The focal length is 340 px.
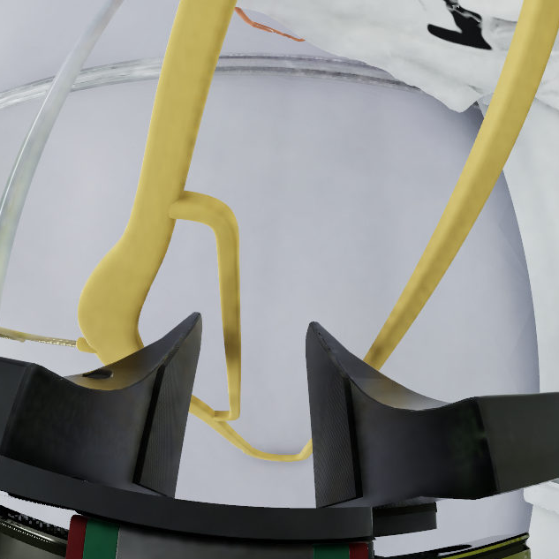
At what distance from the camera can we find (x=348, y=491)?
74 mm

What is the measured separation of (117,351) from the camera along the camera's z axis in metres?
0.136

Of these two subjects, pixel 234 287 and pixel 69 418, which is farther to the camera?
pixel 234 287

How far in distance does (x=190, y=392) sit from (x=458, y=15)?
1.323ft

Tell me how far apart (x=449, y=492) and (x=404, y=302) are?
77 mm

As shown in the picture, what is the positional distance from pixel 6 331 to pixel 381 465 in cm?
16.3

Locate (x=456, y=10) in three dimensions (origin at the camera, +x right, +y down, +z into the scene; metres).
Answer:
(0.178, -0.274, 0.242)

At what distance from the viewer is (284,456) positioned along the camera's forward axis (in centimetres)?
29.6

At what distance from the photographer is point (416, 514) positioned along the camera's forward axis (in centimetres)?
6.5

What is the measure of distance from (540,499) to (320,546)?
0.407 metres

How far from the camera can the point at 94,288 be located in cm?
10.4

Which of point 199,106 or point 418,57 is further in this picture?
point 418,57

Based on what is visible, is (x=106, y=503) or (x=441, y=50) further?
(x=441, y=50)

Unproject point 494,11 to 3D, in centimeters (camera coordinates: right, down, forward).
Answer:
(20.8, -26.3, 21.7)

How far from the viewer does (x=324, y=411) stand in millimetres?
107

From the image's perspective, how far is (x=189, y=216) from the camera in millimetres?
83

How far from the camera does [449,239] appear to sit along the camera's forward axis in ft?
0.282
